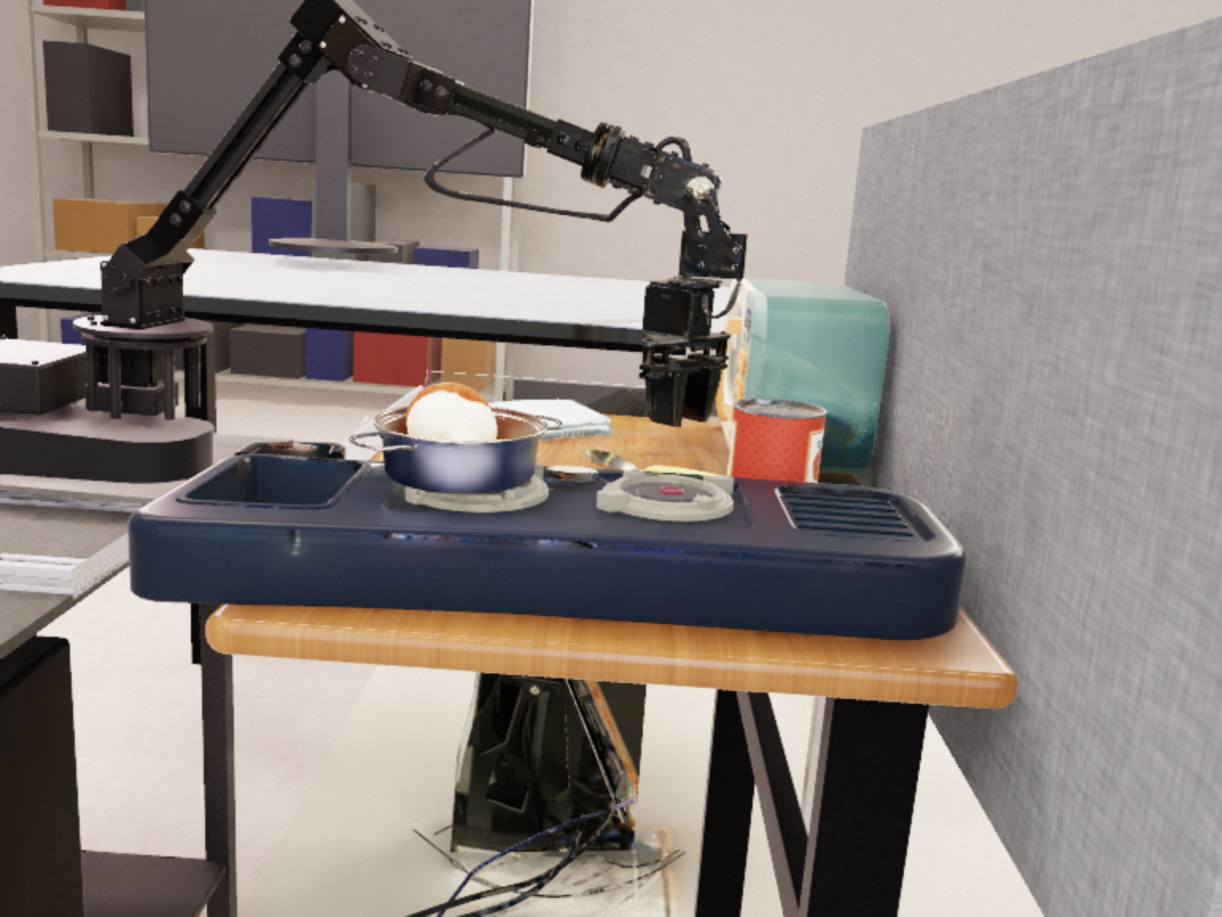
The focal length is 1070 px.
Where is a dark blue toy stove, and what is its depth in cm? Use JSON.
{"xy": [681, 522], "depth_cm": 60.6}
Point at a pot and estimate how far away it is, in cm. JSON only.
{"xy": [454, 475], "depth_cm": 58.6}
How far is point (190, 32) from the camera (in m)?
1.660
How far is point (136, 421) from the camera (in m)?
0.872
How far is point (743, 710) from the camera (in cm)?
101.6
